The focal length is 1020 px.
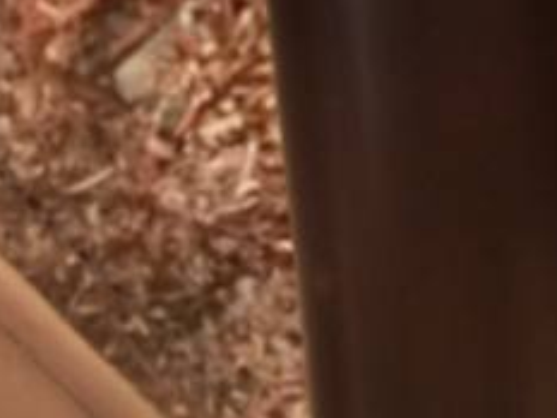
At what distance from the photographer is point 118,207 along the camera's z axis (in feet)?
1.454

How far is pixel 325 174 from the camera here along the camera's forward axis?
0.207 feet

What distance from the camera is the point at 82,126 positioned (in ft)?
1.447

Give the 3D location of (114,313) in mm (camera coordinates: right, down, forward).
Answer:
(-65, 42, 426)

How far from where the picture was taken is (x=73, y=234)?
0.449 metres

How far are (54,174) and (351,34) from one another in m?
0.398

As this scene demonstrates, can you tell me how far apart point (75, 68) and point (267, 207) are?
9.7 centimetres

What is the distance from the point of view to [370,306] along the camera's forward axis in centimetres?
6.3

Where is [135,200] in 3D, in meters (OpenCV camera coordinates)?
(-0.058, -0.003, 0.441)

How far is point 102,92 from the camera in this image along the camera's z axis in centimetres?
43.7

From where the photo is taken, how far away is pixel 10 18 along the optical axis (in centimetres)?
44.0

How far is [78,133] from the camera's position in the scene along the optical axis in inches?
17.39

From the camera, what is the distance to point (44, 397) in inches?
15.17

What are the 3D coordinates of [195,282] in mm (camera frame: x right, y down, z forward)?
(-34, 31, 441)
